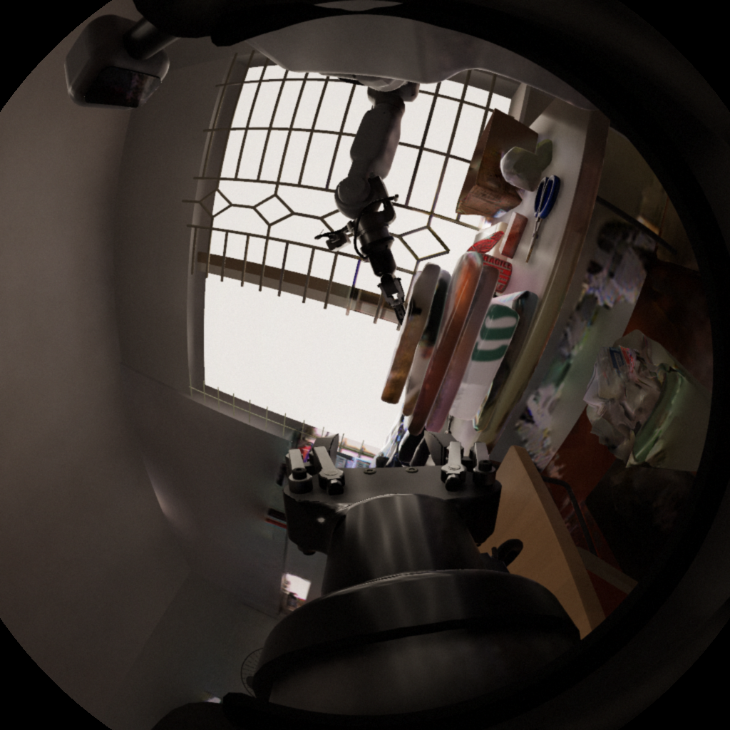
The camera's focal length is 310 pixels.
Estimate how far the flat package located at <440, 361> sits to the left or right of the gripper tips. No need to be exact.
4 inches right.
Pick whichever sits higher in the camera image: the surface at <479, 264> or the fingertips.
The surface at <479, 264>.
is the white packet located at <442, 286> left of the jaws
No.
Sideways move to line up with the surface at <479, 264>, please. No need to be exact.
5 inches right.
